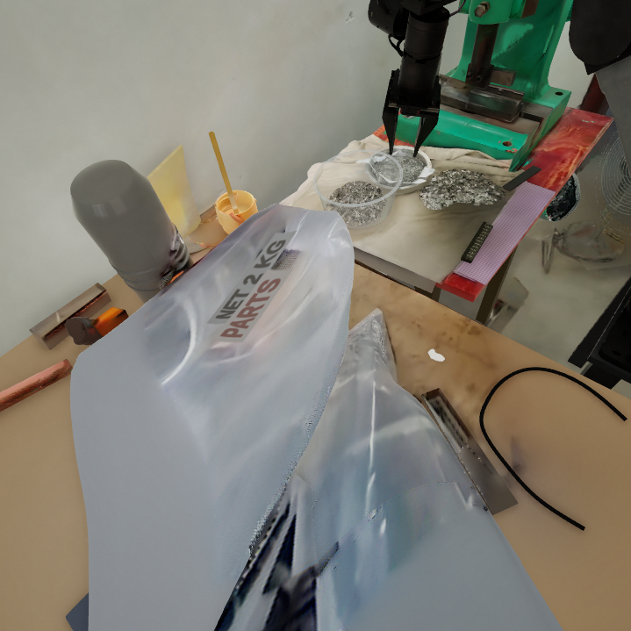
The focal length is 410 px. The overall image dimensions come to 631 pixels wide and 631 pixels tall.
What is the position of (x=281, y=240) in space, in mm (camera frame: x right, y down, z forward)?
(-44, -98, 537)

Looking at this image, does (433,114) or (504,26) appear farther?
(504,26)

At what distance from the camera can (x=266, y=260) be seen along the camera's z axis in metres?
0.534

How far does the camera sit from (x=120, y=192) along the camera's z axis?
1.601 feet

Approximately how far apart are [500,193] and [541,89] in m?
0.289

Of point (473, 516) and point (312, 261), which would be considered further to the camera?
point (312, 261)

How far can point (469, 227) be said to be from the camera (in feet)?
2.270

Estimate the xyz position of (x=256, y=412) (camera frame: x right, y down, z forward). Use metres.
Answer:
(-0.060, 0.099, 0.425)

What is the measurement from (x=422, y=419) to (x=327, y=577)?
18.6cm

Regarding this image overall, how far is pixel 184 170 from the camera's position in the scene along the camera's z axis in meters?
0.646

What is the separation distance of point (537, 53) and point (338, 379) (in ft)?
2.415

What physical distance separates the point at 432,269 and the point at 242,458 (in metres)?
0.408

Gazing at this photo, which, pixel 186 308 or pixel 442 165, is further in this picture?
pixel 442 165

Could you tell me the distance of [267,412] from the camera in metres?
0.424

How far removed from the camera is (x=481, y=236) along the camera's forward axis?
26.27 inches

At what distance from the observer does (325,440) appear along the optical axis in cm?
46.7

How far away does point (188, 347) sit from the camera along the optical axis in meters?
0.503
